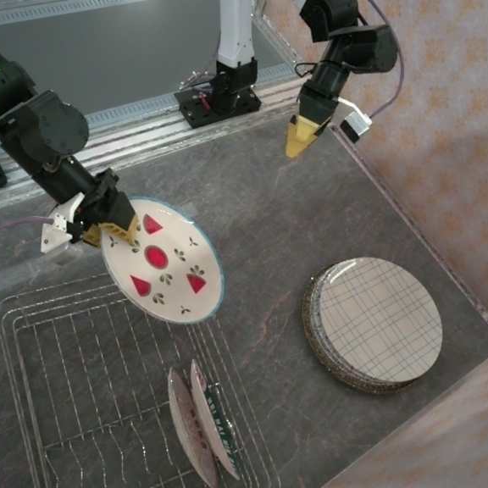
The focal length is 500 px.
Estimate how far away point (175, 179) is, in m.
1.056
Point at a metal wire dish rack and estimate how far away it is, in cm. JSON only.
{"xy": [18, 297], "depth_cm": 74.3}
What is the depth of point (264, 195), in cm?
109.0
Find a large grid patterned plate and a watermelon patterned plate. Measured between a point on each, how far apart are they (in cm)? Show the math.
Large grid patterned plate: pixel (357, 312), depth ≈ 95.9 cm
Watermelon patterned plate: pixel (192, 282), depth ≈ 72.9 cm
Gap across the image ≈ 30.6 cm
Depth gap = 95.9 - 72.9 = 23.0 cm
Total distance = √(gap across the image² + depth gap²) = √(30.6² + 23.0²) = 38.3 cm
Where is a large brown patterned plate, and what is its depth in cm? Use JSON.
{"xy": [307, 297], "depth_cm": 96.1}
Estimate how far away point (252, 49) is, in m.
1.039
